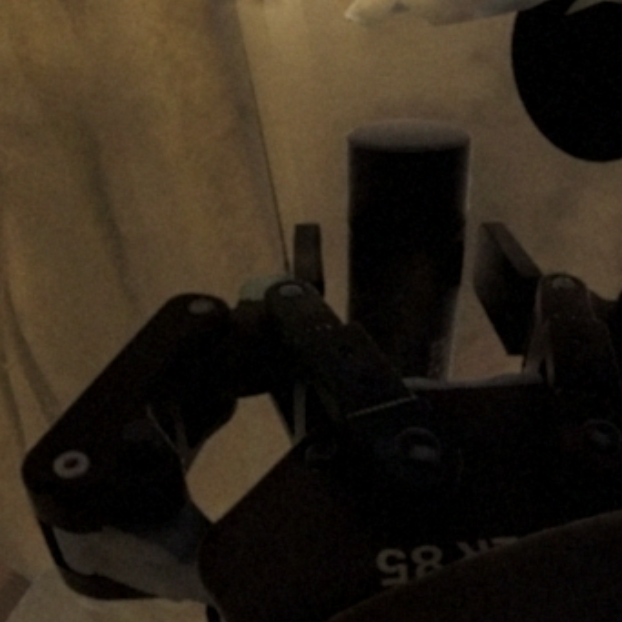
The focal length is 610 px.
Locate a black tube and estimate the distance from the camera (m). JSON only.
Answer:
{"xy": [399, 226], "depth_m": 0.145}

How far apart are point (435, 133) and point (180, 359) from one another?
0.084m

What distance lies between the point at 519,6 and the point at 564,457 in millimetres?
62

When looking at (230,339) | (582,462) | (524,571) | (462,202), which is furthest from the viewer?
(462,202)

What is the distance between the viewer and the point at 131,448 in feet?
0.276

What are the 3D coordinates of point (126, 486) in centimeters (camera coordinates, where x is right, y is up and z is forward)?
(-2.4, -2.4, 7.8)

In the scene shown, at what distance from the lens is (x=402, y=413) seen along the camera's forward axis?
3.31 inches

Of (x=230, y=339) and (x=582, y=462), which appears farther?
(x=230, y=339)

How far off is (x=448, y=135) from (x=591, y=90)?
38 millimetres

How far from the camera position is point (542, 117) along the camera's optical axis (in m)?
0.122

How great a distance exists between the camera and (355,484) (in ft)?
0.272

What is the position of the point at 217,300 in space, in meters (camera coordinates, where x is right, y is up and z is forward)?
(-0.019, 0.002, 0.123)

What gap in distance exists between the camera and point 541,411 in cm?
9.5

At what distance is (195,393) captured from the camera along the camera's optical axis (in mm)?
124

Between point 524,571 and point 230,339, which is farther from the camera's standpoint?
point 230,339

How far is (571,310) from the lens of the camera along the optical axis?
0.384 ft

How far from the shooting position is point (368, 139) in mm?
142

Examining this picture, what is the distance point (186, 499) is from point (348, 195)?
0.093m
